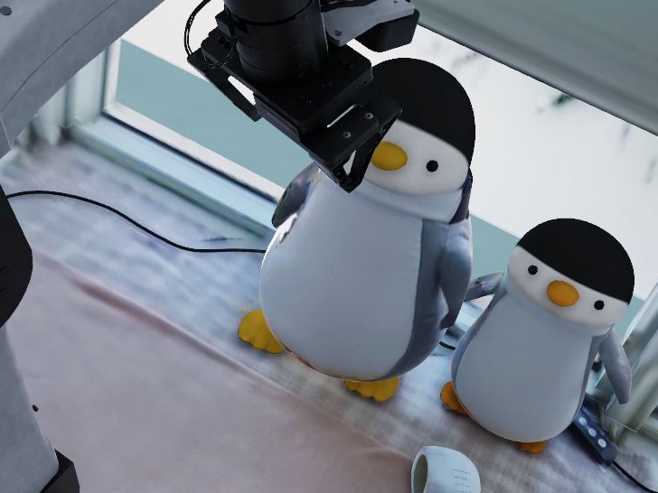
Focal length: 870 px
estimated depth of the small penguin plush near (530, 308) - 79 centimetres
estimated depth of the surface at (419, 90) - 75 centimetres
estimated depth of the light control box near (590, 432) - 89 centimetres
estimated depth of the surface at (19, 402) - 49 centimetres
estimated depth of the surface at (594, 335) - 79 centimetres
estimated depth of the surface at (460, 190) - 80 centimetres
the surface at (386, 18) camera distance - 57 centimetres
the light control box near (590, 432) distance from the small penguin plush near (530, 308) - 19 centimetres
